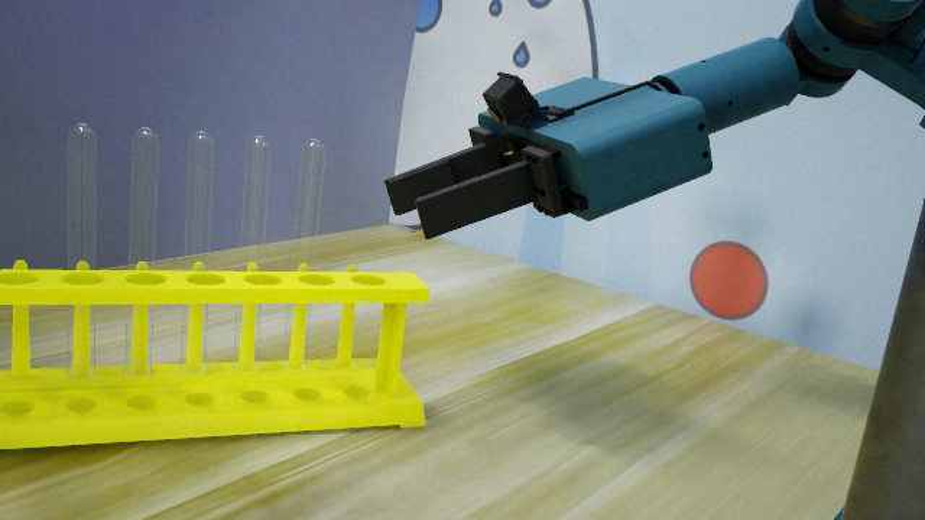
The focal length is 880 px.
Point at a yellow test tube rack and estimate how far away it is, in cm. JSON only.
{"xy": [308, 406], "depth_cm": 52.3}
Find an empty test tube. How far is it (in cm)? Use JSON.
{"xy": [255, 185], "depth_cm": 52.7}
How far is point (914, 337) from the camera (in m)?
0.21
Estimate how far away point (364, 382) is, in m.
0.57
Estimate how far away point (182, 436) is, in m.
0.49
